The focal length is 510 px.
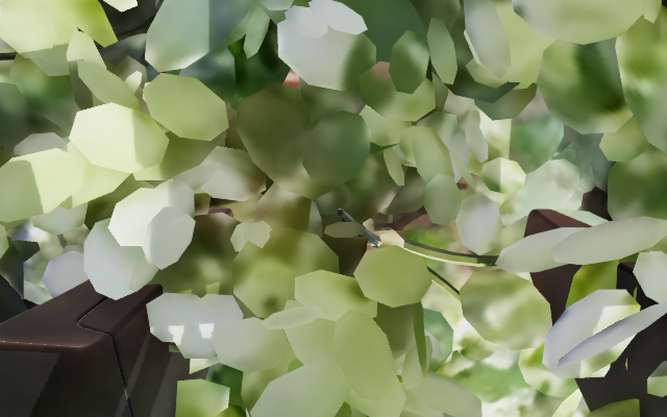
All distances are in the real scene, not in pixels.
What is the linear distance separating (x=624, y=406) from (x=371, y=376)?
0.049m

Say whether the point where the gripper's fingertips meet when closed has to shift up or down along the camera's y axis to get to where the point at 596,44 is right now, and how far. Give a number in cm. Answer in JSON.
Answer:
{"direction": "up", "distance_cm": 2.7}

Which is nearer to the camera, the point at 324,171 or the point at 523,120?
the point at 324,171

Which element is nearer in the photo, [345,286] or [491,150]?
[345,286]

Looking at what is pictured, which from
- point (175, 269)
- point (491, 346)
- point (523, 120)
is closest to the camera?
point (175, 269)

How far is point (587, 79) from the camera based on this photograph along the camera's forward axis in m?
0.067

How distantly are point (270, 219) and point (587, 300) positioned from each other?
4.5cm

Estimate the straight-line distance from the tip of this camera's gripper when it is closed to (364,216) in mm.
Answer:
27

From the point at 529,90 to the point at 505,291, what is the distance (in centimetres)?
3.7

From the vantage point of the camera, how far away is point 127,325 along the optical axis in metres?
0.061

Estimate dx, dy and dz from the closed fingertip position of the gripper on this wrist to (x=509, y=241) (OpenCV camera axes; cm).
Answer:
(3.2, 0.3, 1.3)

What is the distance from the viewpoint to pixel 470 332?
14.9 cm

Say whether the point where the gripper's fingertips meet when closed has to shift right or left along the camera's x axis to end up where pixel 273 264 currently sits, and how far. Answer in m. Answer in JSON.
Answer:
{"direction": "left", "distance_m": 0.017}

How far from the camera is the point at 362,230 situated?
6.7 cm

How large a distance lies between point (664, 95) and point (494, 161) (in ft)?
0.138

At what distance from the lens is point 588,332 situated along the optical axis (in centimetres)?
7.1

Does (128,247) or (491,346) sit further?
(491,346)

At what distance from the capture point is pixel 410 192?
92mm

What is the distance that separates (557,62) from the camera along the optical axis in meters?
0.067

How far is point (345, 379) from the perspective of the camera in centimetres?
4.7

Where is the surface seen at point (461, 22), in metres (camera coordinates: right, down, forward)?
(0.019, -0.028, 0.078)

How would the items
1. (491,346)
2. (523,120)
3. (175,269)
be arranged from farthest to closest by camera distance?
1. (491,346)
2. (523,120)
3. (175,269)

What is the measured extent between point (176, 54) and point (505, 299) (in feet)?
0.234

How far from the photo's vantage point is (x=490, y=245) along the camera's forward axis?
0.310ft

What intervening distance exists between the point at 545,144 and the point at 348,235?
74mm

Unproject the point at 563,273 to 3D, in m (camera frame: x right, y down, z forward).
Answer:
(0.042, 0.012, 0.093)

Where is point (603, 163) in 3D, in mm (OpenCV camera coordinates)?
(74, -12, 139)
